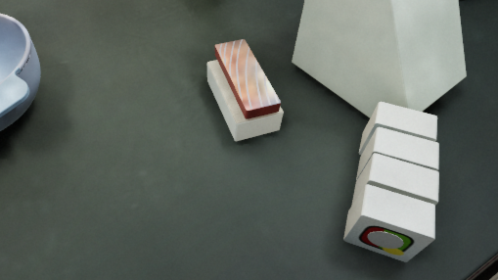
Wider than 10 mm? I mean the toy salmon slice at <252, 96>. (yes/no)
Yes

